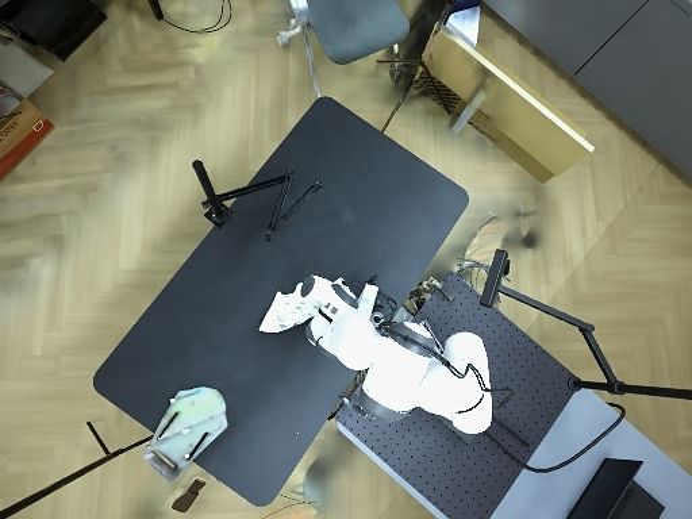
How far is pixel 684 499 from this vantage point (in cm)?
165.4

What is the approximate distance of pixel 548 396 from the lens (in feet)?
5.44

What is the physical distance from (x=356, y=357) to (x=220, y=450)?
2.460 ft

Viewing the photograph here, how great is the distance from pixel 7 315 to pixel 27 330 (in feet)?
0.39

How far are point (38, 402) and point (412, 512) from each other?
1773 mm

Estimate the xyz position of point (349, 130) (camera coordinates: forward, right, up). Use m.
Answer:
(1.785, 0.013, 0.482)

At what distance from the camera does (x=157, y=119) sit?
2476 mm

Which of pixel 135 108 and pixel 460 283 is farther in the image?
pixel 135 108

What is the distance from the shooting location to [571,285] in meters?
2.54

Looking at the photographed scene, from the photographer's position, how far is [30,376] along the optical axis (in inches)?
84.91

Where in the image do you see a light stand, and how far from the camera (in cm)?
(414,77), 230.5 cm

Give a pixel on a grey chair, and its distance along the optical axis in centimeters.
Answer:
(354, 26), 220.4 centimeters

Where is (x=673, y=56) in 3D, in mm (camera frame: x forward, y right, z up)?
(2249, 1543, 957)

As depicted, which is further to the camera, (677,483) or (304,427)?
(677,483)

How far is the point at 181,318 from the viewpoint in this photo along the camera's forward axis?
1.58m

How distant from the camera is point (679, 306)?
101.91 inches

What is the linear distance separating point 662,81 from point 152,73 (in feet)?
8.56

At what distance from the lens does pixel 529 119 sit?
2.32 meters

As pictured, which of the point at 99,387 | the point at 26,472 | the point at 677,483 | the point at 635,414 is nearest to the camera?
the point at 99,387
